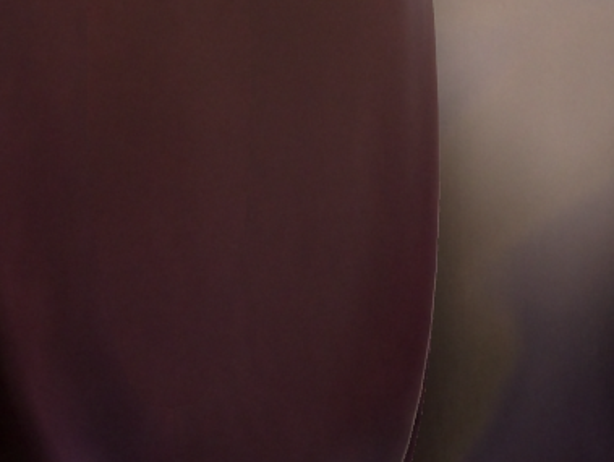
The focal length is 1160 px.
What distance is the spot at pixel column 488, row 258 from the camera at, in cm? 14.2
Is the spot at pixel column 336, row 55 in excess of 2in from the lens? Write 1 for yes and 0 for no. 1
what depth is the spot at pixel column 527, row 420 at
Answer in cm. 13.7
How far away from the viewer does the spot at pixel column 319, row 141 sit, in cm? 11.4
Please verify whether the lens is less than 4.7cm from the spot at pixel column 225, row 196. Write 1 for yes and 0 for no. 0
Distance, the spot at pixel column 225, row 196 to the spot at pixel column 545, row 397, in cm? 5.0
